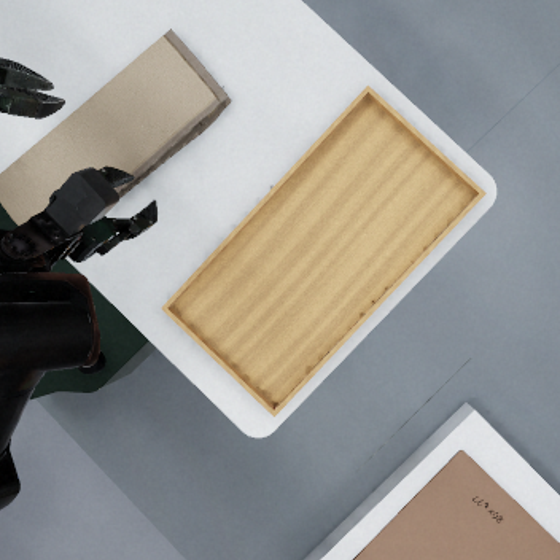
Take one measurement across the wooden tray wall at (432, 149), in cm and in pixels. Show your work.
Actual size ≈ 25.4 cm
Edge pixels: (367, 90), (483, 196)
Size in pixels = √((483 − 367)² + (196 − 90)²) = 157 px
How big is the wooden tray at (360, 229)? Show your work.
Actual size ≈ 48.3 cm
Edge pixels: (223, 357), (421, 145)
Size in pixels = √((421 − 223)² + (357 − 145)²) = 290 px
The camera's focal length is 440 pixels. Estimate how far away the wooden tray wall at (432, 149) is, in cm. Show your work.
Distance from the camera = focal length × actual size ÷ size in pixels = 440 × 25.4 ÷ 157 = 71.2 cm
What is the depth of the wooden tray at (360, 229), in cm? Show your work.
Distance from the camera = focal length × actual size ÷ size in pixels = 440 × 48.3 ÷ 290 = 73.3 cm
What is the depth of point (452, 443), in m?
1.416
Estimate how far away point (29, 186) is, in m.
0.753
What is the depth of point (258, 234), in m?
0.747
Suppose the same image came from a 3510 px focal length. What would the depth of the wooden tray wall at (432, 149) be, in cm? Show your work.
Distance from the camera = focal length × actual size ÷ size in pixels = 3510 × 25.4 ÷ 157 = 567.9 cm
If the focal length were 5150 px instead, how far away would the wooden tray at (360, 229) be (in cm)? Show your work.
Distance from the camera = focal length × actual size ÷ size in pixels = 5150 × 48.3 ÷ 290 = 857.7 cm
